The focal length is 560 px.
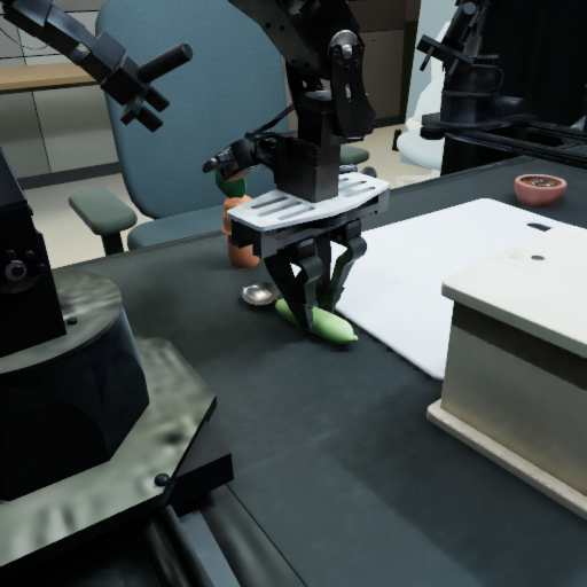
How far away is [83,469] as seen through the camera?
31.0 cm

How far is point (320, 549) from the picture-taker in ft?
1.016

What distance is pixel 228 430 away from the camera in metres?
0.397

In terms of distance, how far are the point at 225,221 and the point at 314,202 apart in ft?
0.638

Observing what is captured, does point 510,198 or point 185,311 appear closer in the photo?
point 185,311

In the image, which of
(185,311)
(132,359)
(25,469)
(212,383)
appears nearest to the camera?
(25,469)

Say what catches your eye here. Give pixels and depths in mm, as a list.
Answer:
- small reddish brown bowl [530, 193]: 769 mm

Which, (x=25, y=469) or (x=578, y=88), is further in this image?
(x=578, y=88)

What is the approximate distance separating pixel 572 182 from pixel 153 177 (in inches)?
33.45

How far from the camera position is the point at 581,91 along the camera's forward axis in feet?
3.751

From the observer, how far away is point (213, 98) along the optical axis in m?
1.291

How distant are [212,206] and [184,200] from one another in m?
0.076

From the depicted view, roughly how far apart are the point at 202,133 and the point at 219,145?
50mm

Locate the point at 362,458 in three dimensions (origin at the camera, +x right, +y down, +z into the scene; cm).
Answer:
(4.5, 10.8, 37.0)

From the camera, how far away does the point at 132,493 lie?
11.65 inches

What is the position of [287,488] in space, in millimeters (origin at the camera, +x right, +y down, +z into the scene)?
(-4, 121, 349)

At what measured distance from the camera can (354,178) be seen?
499 millimetres

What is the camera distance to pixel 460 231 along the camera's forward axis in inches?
27.45
